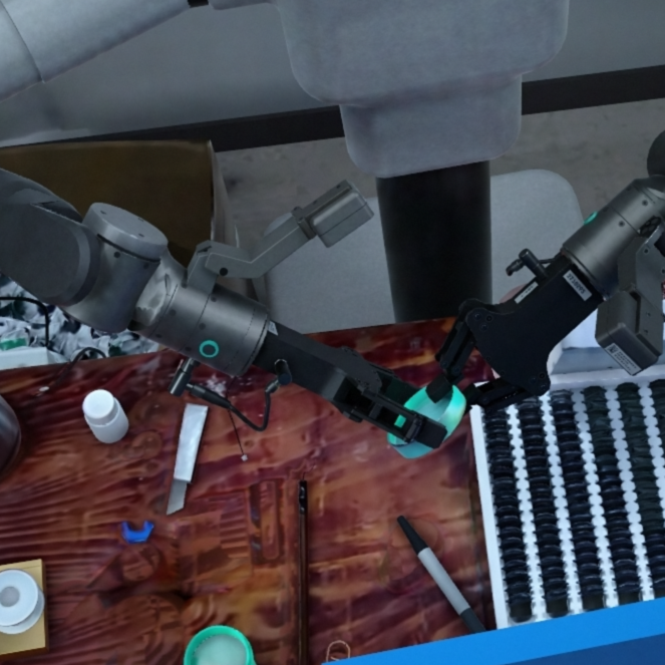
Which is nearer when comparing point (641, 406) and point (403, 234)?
point (641, 406)

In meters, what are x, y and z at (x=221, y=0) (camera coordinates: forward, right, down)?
(1.220, -0.096, -0.285)

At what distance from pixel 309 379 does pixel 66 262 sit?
197 mm

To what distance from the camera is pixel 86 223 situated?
0.99 m

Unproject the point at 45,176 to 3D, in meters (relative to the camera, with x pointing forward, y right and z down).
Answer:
(1.996, -0.399, -0.218)

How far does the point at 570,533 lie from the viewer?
1348mm

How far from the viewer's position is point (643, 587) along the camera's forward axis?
1.32 m

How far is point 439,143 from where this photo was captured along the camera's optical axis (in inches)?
55.86

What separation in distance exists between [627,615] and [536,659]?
5.3 centimetres

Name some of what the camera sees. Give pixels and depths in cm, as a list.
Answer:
- white utility knife [187,472]: 148.6 cm
- green cup [227,649]: 135.2 cm

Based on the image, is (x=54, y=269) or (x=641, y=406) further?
(x=641, y=406)

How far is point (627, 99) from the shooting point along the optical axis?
2.48 meters

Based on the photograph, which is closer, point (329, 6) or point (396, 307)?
point (329, 6)

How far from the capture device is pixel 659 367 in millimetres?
1395

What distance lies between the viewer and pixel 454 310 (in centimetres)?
176.1

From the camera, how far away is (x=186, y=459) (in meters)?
1.49

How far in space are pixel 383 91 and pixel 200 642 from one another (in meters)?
0.53

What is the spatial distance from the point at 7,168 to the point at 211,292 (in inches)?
41.03
